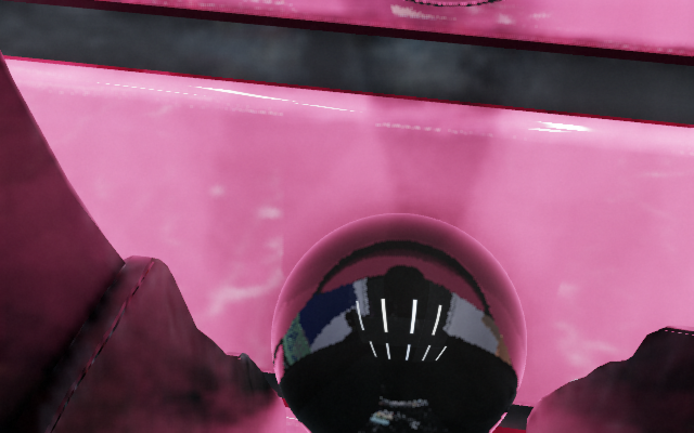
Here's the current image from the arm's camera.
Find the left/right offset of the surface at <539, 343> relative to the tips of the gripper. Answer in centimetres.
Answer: About 2.0cm right, I think.
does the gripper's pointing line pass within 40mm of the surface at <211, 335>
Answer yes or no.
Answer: yes
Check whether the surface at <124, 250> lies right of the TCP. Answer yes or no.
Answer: no
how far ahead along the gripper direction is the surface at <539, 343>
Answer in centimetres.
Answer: 0.9cm more.
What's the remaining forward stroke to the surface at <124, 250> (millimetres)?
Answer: Estimated 13mm.
